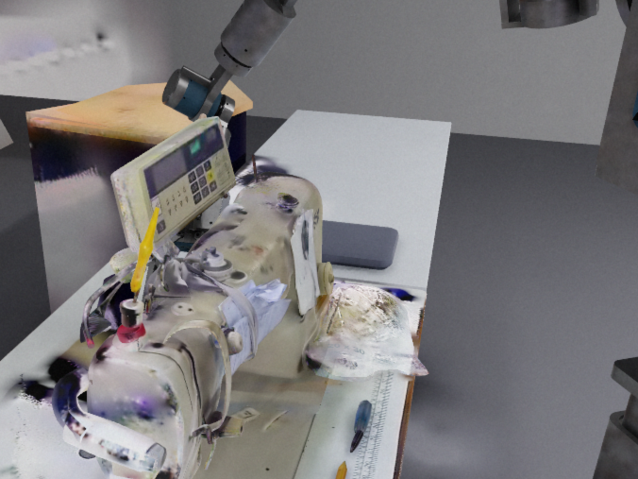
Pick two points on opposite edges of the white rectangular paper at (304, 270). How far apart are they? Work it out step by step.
Real size ~ 12.1 cm
Endpoints: (300, 215), (308, 310)
Size in pixels = sqrt((308 - 300)**2 + (310 - 215)**2) = 95 px
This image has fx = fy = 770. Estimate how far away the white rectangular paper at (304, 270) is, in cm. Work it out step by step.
Distance from the camera = focal length * real size / size in pixels = 770 * 12.1 / 95 = 98.1 cm
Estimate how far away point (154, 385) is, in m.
0.607
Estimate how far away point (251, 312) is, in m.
0.725
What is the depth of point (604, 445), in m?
0.742
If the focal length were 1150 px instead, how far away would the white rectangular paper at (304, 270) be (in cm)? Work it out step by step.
Distance from the camera = focal length * real size / size in pixels = 1150 * 12.1 / 95 = 146.5 cm
